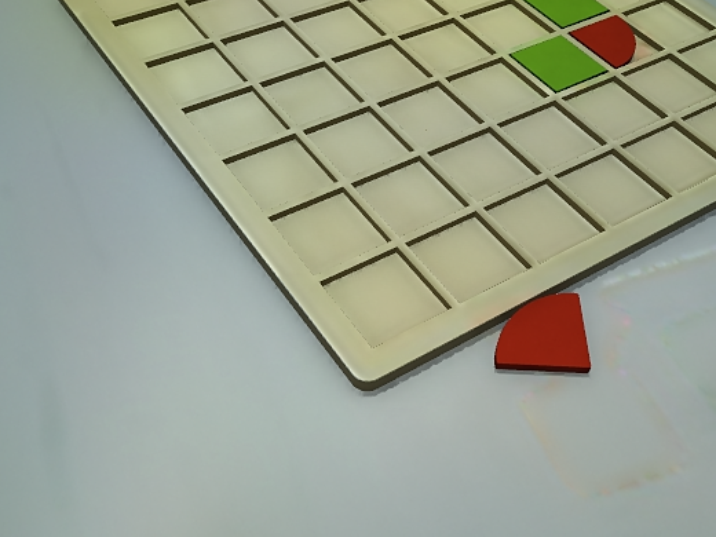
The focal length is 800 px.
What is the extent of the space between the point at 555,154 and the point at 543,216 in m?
0.030

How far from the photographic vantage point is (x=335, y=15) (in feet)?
1.025

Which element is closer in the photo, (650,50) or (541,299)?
(541,299)

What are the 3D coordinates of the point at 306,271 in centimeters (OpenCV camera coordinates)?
(-1.4, 0.1, 22.5)

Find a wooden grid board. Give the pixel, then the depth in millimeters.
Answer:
[355,130], 269 millimeters

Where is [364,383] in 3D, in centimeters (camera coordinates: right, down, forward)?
(0.2, 2.9, 20.3)

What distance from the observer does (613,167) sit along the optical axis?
26.2 cm

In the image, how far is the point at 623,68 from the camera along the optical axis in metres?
0.293

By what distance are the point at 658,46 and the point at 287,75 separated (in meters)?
0.143

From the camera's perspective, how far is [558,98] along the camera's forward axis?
280mm

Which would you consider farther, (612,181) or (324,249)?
(612,181)

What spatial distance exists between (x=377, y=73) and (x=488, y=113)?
4.3cm

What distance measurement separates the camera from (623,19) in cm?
31.3

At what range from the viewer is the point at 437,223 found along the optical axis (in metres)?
0.238

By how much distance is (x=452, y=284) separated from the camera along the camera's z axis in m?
0.227

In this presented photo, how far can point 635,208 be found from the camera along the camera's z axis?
0.818 ft

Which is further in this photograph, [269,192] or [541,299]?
[269,192]

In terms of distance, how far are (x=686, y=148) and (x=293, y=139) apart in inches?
5.26
